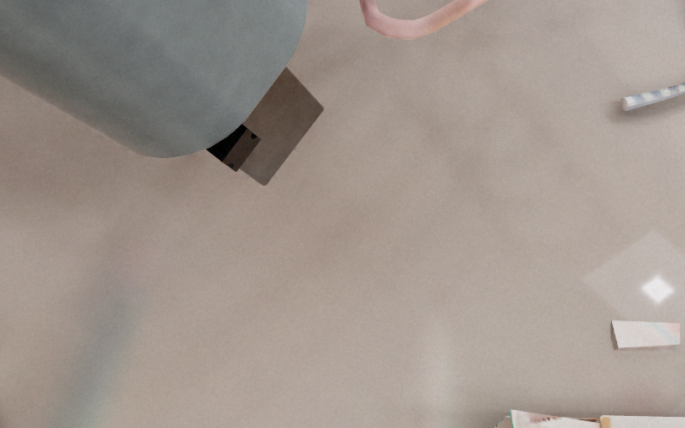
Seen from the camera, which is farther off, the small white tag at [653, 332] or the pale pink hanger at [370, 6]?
the small white tag
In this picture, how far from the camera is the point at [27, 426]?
around 33.0 cm
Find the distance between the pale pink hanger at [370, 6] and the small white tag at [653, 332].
around 19.1 cm
